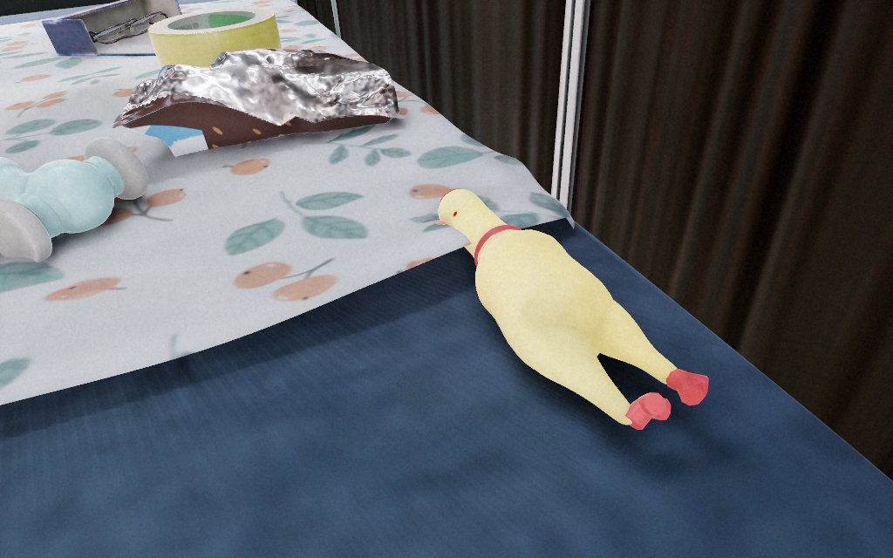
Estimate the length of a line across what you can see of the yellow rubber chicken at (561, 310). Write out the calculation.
Physical span ≈ 3.5 cm
Edge pixels: (519, 357), (593, 275)
Apparent span = √((593 − 519)² + (357 − 275)²) = 110 px
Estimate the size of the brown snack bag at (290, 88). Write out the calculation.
Physical span ≈ 16.4 cm
Edge pixels: (116, 117), (388, 73)
Apparent span = √((388 − 116)² + (117 − 73)²) = 276 px
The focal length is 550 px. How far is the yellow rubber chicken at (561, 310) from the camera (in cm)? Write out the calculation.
Distance from the camera = focal length × physical span / apparent span = 550 × 3.5 / 110 = 17.5 cm
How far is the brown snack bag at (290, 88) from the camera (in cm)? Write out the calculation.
Distance from the camera = focal length × physical span / apparent span = 550 × 16.4 / 276 = 32.7 cm
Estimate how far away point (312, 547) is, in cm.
13.7
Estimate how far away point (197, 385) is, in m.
0.185
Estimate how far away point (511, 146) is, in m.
0.780
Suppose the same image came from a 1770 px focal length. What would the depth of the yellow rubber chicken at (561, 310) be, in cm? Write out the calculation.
Distance from the camera = focal length × physical span / apparent span = 1770 × 3.5 / 110 = 56.3 cm
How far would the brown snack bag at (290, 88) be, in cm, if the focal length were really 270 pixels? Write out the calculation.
Distance from the camera = focal length × physical span / apparent span = 270 × 16.4 / 276 = 16.0 cm
